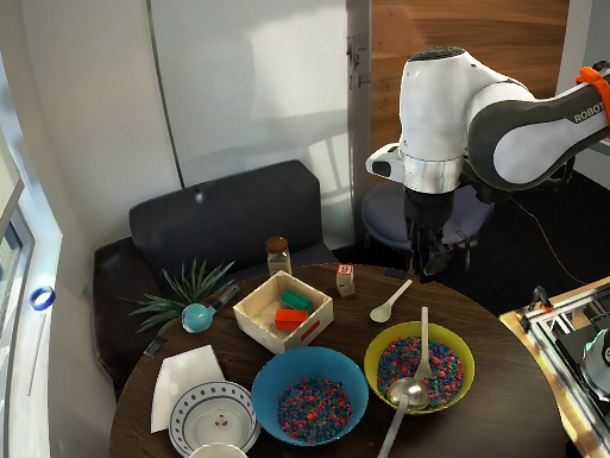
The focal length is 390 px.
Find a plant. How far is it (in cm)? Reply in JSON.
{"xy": [169, 314], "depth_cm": 127.0}
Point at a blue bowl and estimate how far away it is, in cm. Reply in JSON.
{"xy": [325, 368], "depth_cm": 60.1}
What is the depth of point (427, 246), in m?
0.564
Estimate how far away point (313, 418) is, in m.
0.539
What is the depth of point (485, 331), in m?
0.700
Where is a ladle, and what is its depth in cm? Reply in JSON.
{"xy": [409, 394], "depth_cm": 51.3}
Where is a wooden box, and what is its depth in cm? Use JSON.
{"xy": [266, 296], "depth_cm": 74.1}
